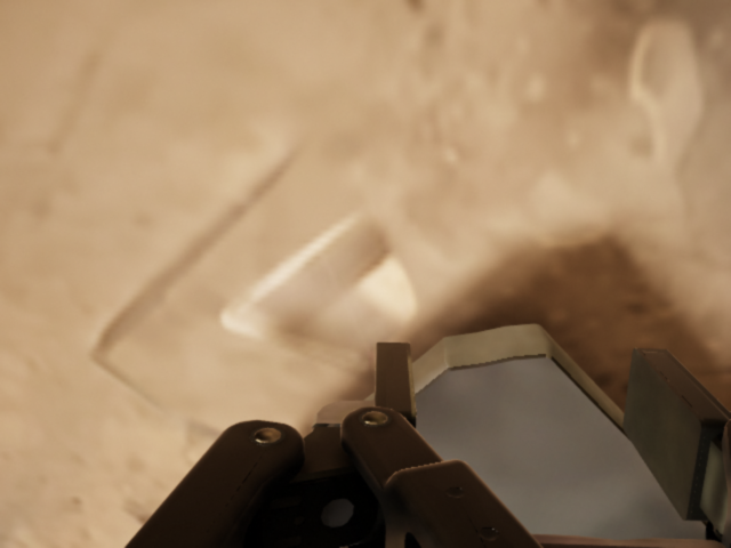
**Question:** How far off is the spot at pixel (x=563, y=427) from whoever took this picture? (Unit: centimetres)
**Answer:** 21.5

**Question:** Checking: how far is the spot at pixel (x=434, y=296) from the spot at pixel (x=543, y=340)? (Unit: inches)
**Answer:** 1.8

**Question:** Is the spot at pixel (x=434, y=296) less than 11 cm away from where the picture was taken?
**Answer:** no

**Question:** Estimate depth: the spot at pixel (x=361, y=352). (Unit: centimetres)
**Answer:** 25.1

